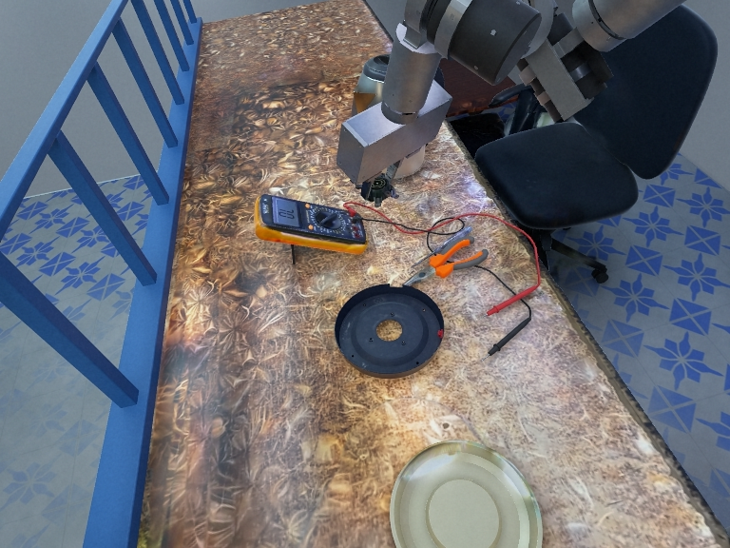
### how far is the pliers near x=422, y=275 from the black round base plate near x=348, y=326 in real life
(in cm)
About 14.3 cm.

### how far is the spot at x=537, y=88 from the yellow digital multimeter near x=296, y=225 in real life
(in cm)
About 39.4 cm.

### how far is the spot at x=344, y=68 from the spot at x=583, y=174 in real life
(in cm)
About 90.6 cm.

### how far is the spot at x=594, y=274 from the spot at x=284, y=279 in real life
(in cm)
About 160.5 cm.

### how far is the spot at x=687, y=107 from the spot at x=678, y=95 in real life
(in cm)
About 4.6 cm.

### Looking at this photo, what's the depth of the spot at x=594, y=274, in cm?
About 189.1 cm.

